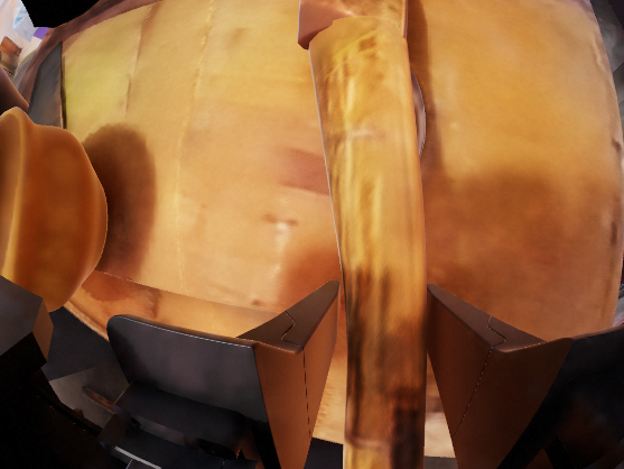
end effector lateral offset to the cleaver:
Left: 35.0 cm
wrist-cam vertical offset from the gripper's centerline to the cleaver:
Up: 15.0 cm
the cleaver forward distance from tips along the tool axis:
10.0 cm
